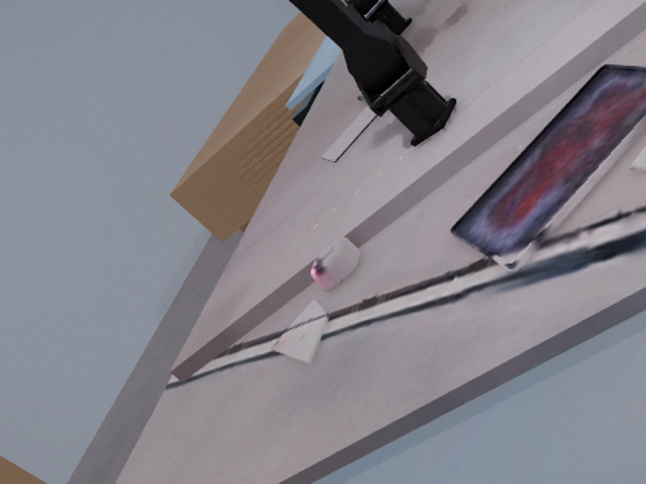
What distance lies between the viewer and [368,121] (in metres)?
1.661

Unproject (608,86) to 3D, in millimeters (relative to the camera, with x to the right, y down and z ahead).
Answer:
(303, -165, 1025)

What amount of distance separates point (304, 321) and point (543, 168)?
39.0cm

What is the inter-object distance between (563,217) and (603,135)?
11.2cm

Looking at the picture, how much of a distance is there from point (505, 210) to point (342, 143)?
72.2cm

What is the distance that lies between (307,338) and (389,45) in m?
0.403

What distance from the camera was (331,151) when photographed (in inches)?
67.44

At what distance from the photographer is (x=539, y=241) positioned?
35.12 inches

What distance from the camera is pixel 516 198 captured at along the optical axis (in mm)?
1003

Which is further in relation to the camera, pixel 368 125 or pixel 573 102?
pixel 368 125

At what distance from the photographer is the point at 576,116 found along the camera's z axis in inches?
40.74

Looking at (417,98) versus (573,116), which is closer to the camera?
(573,116)

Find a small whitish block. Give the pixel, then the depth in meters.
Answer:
(343, 262), 1.248 meters

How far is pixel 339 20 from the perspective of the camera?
4.184 feet

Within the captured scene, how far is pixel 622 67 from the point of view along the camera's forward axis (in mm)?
1025

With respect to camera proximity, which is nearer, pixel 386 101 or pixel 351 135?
pixel 386 101

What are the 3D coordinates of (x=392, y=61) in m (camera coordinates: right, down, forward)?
(0.092, -0.241, 1.293)

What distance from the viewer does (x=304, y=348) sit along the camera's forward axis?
117.1cm
